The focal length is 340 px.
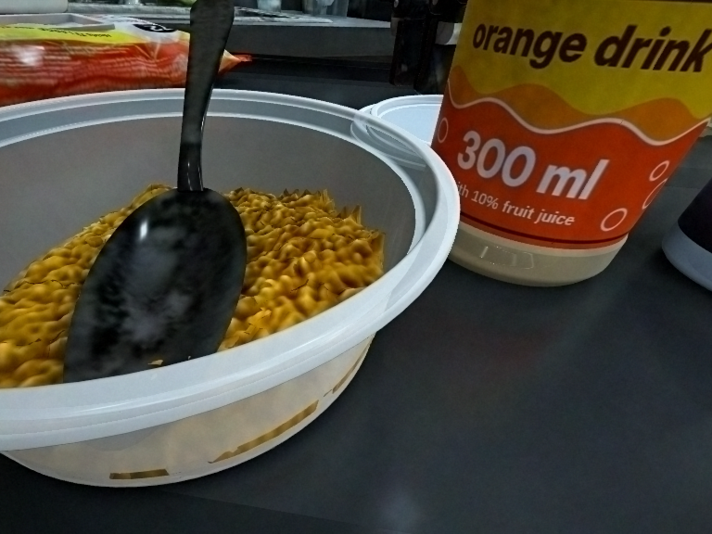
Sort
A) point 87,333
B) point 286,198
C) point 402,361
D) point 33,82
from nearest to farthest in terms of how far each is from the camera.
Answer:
point 87,333, point 402,361, point 286,198, point 33,82

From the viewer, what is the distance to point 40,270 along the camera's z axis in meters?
0.082

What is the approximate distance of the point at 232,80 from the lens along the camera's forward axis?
0.312m

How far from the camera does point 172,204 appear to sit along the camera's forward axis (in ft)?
0.285

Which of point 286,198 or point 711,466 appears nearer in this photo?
point 711,466

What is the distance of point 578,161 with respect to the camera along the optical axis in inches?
3.39

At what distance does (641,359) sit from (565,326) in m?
0.016

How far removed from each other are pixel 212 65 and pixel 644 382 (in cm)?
14.5

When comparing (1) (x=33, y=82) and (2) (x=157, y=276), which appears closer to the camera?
(2) (x=157, y=276)

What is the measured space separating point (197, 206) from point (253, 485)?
0.222 feet

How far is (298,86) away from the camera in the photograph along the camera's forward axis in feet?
1.017

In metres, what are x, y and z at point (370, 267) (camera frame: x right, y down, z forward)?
(0.002, 0.000, 0.088)

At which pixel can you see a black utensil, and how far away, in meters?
[173,275], 0.077 meters

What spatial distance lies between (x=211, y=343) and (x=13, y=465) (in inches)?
1.59

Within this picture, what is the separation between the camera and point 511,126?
0.288 feet

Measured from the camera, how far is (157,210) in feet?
0.277

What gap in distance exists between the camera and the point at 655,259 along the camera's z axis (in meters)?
0.135

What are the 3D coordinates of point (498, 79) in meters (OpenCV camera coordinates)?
(0.032, -0.044, 0.086)
